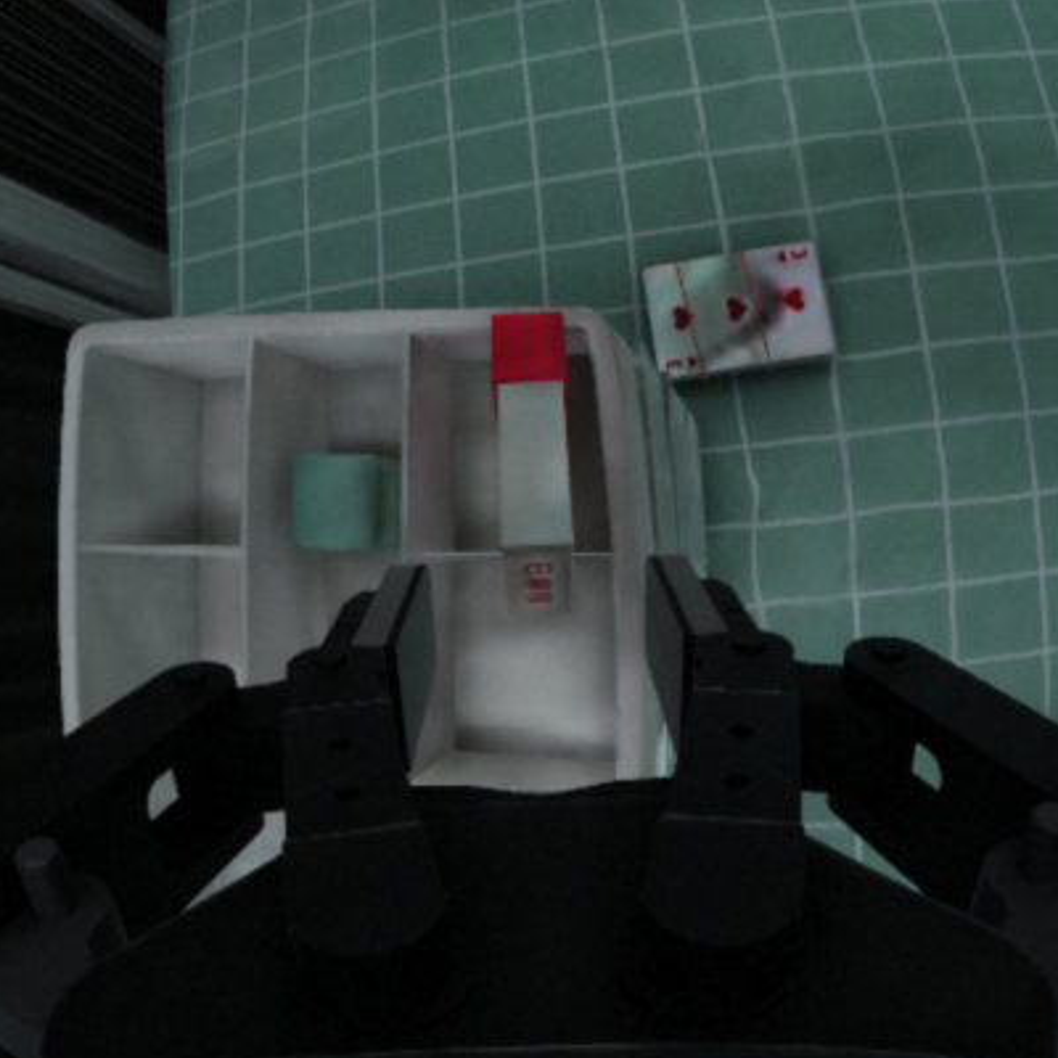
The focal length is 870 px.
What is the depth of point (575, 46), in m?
0.45
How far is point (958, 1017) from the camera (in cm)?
4.9
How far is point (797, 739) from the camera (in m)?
0.08
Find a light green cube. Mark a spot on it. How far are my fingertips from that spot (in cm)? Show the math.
Where the fingertips would meet: pixel (539, 621), depth ≈ 15.3 cm
Light green cube: pixel (331, 485), depth ≈ 22.9 cm
Ahead = object depth − fingertip depth = 22.9 − 15.3 = 7.6 cm
Right of the fingertips ≈ -5.5 cm
Down from the fingertips ≈ -2.0 cm
Distance = √(ahead² + right² + down²) = √(7.6² + (-5.5)² + (-2.0)²) = 9.6 cm
